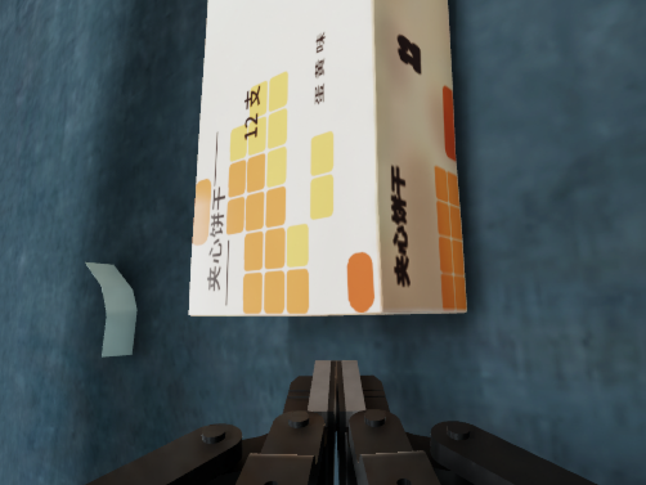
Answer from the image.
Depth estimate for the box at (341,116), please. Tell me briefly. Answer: About 14.0 cm.
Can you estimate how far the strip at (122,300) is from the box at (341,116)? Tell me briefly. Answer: Around 22.0 cm.
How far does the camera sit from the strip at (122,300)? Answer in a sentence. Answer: It's roughly 30.1 cm from the lens.
